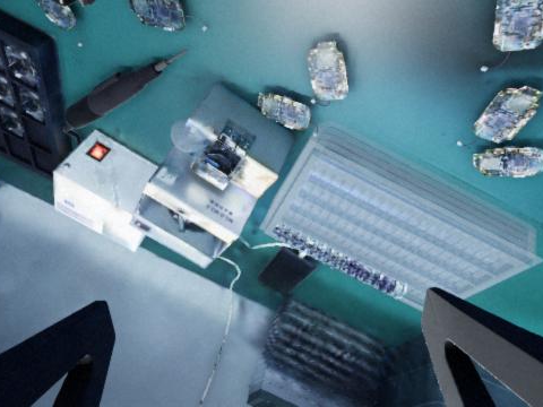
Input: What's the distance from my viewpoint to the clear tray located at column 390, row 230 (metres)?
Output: 0.531 m
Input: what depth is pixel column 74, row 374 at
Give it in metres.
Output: 0.100 m
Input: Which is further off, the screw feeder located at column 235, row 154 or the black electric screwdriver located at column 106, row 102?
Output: The black electric screwdriver
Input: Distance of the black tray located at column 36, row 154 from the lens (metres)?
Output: 0.751 m
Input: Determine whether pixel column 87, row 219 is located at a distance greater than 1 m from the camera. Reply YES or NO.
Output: NO
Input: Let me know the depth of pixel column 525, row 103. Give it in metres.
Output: 0.372 m
